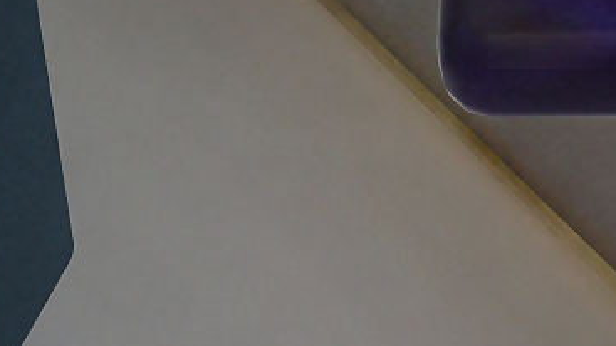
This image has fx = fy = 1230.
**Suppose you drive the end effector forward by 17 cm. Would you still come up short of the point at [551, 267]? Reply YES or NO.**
YES

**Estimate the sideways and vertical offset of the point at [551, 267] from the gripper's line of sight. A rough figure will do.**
Right by 2 cm, down by 22 cm

